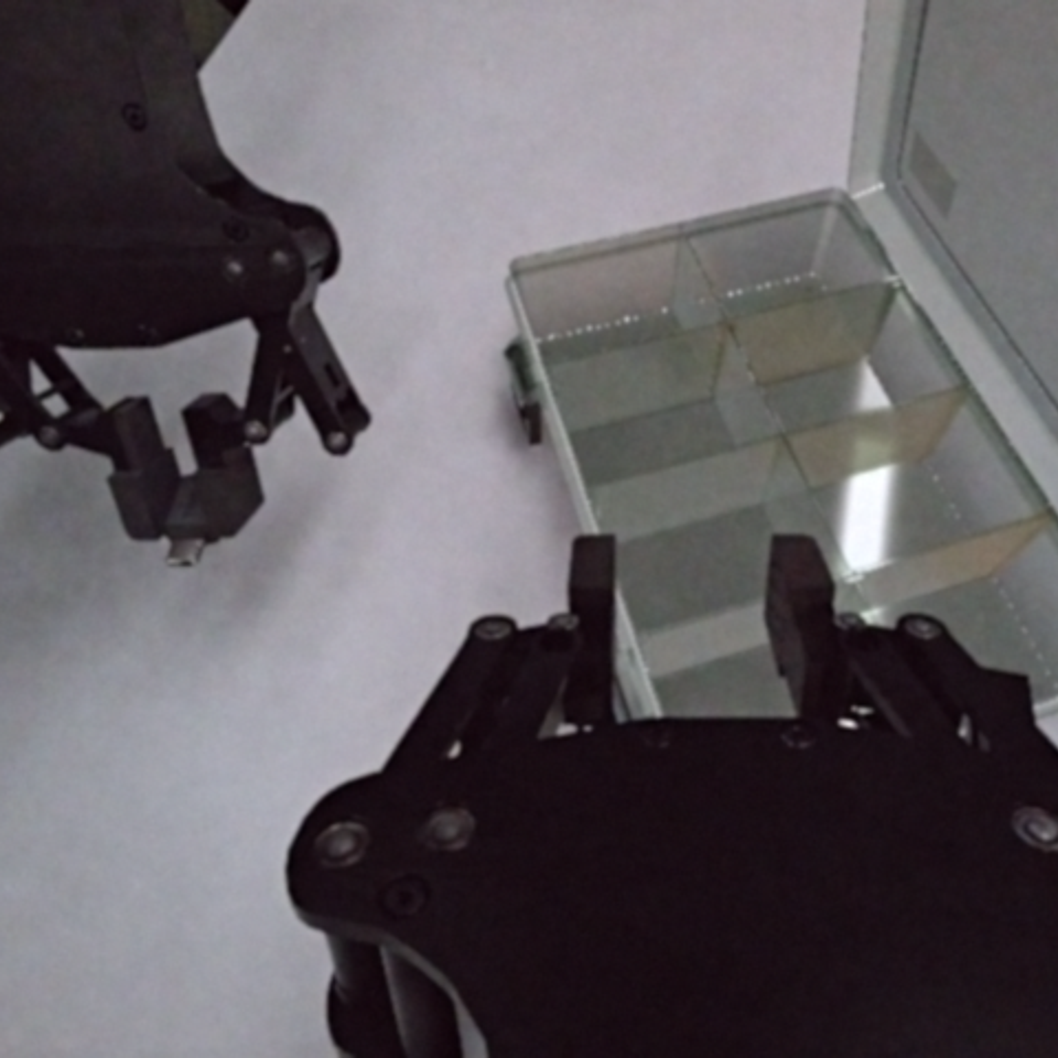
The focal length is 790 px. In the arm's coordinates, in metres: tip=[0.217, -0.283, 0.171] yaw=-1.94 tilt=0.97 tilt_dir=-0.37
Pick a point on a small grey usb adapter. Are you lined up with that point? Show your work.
Small grey usb adapter: at (195, 534)
Where the gripper would land if it went straight down: (664, 730)
Gap right in the image ≈ -0.121 m
Gap up in the image ≈ 0.035 m
Image right, in the arm's axes = (cos(yaw), sin(yaw)) = (cos(-1.94), sin(-1.94)) = (-0.361, -0.933)
Image up, in the arm's axes = (-sin(yaw), cos(yaw)) = (0.933, -0.361)
Move = gap right * image right + gap up * image up = -0.121 * (-0.361, -0.933) + 0.035 * (0.933, -0.361) = (0.076, 0.100) m
Target = tip + move = (0.217, -0.283) + (0.076, 0.100) = (0.293, -0.183) m
Distance to move = sqrt(0.076^2 + 0.100^2) = 0.126 m
Lined up (within 0.02 m)? 0.126 >= 0.02, so no
